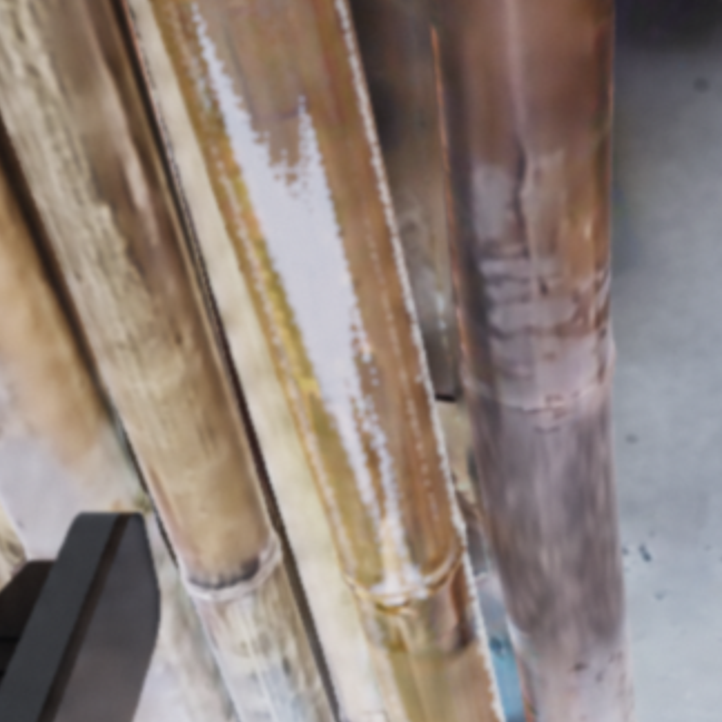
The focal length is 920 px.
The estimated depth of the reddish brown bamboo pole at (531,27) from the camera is 0.327 meters.
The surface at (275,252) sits 0.375 meters from the camera.
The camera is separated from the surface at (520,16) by 0.325 meters.
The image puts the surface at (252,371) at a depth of 0.480 meters.
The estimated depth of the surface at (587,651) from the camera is 0.560 meters.
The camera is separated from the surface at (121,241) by 0.421 meters.
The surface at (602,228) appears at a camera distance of 0.397 meters.
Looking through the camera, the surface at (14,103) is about 0.383 meters away.
